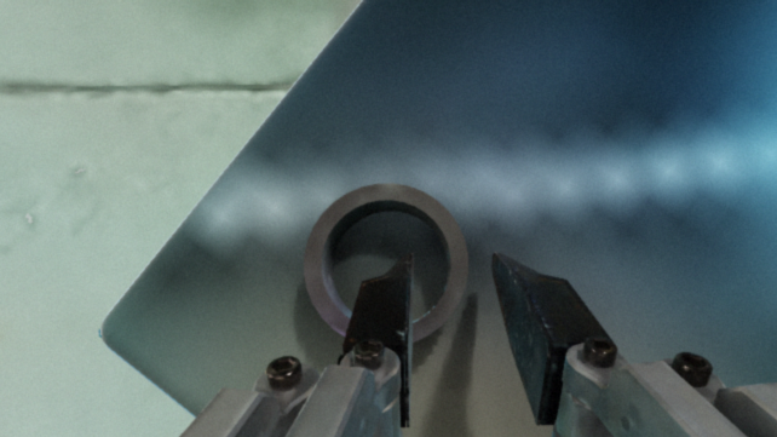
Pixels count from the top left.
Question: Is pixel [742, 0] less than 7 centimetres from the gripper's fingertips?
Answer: Nope.

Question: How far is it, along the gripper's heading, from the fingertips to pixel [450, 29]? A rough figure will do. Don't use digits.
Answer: Six centimetres.

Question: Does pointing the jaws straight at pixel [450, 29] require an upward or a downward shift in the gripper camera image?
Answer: Up.

